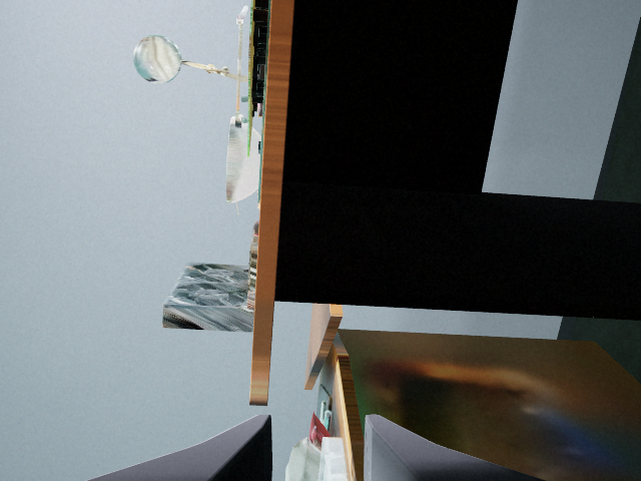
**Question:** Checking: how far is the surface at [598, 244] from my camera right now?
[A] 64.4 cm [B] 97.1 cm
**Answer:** [B]

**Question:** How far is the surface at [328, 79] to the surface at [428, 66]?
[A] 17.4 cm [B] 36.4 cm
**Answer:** [A]

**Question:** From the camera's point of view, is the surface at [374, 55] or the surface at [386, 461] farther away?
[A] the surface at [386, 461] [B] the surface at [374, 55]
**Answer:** [B]

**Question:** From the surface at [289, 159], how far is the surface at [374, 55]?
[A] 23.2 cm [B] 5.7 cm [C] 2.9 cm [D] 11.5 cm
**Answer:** [A]

